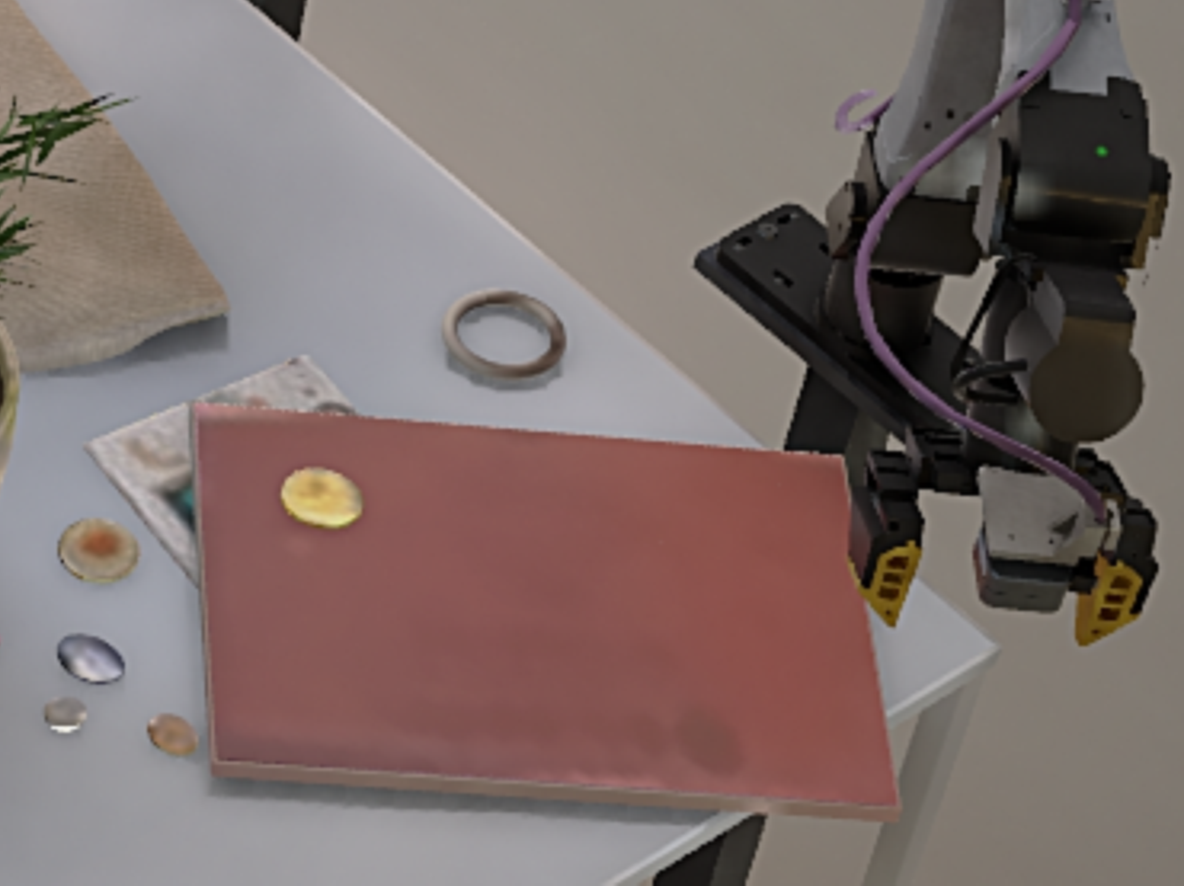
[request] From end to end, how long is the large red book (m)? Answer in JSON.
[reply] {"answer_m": 0.37}
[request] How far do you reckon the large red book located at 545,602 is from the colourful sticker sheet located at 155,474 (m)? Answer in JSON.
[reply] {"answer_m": 0.23}
